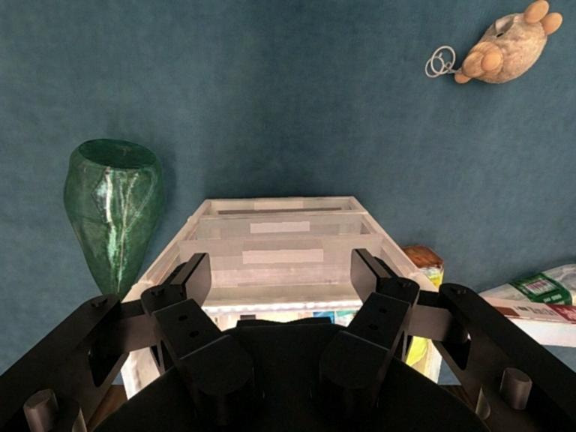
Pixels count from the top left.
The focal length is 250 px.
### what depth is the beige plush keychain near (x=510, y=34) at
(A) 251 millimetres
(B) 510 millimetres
(A) 251 millimetres

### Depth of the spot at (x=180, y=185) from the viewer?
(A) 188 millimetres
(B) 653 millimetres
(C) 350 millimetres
(C) 350 millimetres

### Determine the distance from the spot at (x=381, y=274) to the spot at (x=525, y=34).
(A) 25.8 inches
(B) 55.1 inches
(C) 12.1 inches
(C) 12.1 inches

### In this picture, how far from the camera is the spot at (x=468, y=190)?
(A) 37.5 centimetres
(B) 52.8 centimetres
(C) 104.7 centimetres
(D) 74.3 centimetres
(A) 37.5 centimetres

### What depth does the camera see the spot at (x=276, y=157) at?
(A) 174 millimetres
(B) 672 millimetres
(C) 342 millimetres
(C) 342 millimetres

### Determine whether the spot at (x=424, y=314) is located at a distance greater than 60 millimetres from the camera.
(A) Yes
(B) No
(A) Yes

